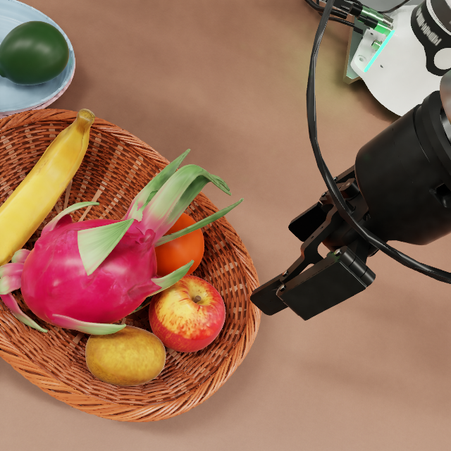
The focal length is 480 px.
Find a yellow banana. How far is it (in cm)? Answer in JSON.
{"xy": [40, 200], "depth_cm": 47.7}
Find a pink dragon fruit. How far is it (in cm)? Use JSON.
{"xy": [105, 254], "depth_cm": 39.0}
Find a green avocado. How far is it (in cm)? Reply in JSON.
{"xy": [41, 63], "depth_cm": 54.4}
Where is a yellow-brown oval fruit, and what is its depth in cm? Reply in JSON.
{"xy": [128, 353], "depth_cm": 41.1}
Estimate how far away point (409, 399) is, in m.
0.55
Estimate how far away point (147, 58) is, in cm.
68.3
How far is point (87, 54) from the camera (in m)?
0.65
